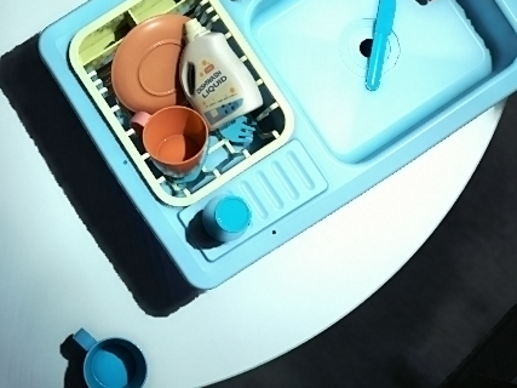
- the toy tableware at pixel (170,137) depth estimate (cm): 122
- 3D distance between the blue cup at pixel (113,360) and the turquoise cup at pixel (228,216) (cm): 22
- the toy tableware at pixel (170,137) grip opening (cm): 6
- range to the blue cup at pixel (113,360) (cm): 124
